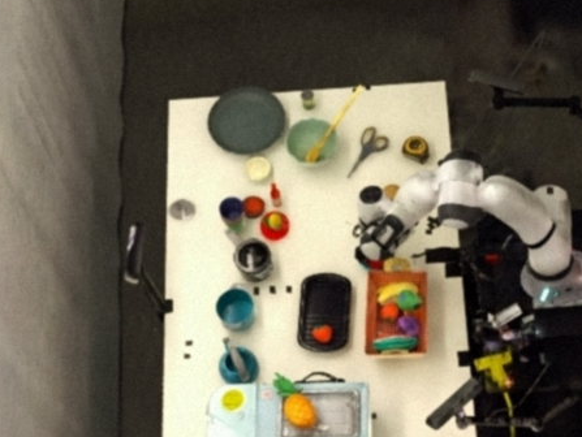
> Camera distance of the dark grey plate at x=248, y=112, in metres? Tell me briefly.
I'd say 4.72 m.
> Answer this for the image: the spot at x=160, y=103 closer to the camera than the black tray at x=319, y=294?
No.
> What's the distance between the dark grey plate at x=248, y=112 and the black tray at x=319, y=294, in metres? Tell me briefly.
My estimate is 0.70 m.
